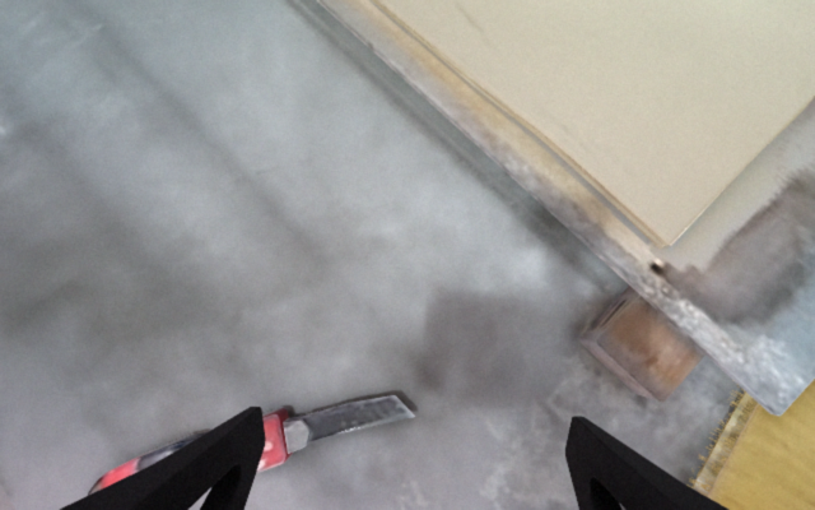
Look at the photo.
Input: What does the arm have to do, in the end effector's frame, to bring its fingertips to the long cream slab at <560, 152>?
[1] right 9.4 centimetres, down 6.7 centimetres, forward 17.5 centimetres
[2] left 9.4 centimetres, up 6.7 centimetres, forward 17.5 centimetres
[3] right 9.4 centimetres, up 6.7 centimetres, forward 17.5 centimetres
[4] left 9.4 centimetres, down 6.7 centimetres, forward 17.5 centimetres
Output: [3] right 9.4 centimetres, up 6.7 centimetres, forward 17.5 centimetres
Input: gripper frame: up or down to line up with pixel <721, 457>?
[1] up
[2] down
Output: [2] down
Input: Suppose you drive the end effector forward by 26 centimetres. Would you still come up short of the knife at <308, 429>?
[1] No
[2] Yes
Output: [1] No
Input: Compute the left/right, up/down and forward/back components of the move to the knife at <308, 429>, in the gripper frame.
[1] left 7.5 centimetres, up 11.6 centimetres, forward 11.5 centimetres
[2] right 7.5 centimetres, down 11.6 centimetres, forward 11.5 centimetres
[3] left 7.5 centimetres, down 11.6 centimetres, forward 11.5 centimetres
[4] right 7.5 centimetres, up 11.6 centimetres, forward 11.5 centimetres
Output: [3] left 7.5 centimetres, down 11.6 centimetres, forward 11.5 centimetres
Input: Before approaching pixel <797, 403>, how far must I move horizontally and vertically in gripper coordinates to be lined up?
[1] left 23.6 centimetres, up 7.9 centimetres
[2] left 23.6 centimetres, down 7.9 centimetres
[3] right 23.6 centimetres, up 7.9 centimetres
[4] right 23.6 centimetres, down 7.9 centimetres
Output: [4] right 23.6 centimetres, down 7.9 centimetres
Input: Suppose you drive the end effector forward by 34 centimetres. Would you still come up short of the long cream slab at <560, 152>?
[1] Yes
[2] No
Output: [2] No
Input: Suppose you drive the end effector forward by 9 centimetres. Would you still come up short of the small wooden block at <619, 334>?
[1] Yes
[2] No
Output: [1] Yes
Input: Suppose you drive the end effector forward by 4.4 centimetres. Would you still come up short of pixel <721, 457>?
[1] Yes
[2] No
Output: [1] Yes
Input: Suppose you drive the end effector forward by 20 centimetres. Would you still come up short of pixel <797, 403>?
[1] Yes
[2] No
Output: [2] No
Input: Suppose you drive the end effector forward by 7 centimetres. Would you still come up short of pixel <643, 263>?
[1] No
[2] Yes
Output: [2] Yes
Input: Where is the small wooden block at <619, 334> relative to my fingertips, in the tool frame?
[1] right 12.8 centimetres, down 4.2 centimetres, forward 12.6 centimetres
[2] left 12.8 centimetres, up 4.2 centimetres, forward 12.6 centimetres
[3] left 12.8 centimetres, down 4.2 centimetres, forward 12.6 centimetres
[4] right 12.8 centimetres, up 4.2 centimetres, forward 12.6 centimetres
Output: [1] right 12.8 centimetres, down 4.2 centimetres, forward 12.6 centimetres
